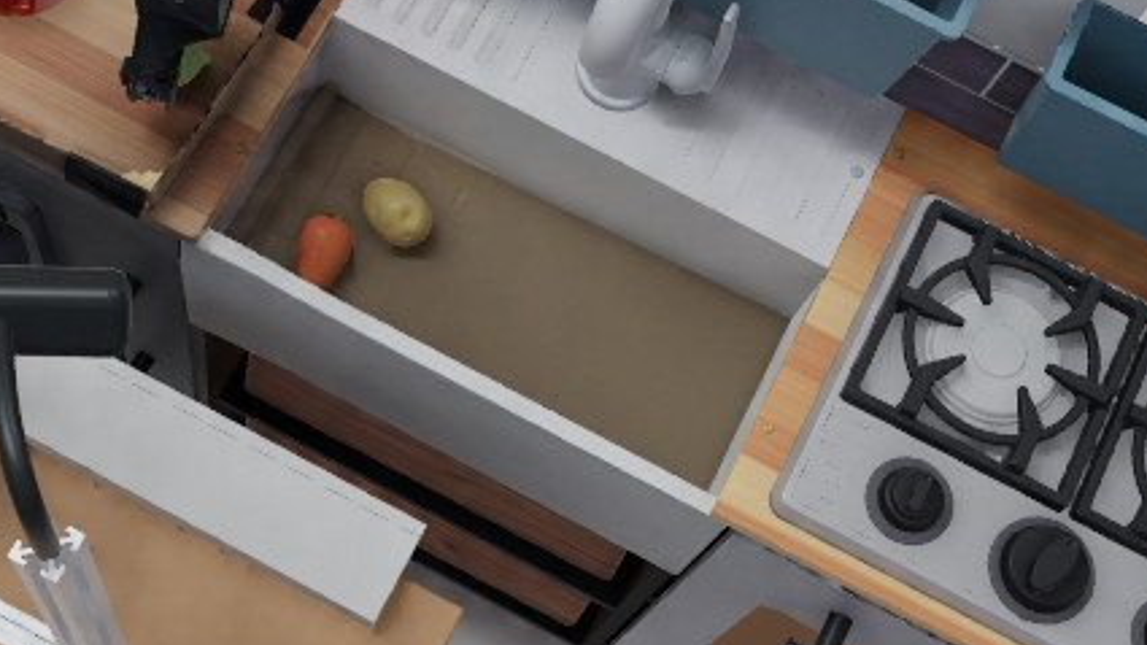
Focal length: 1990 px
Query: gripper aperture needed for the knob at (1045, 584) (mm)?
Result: approximately 47mm
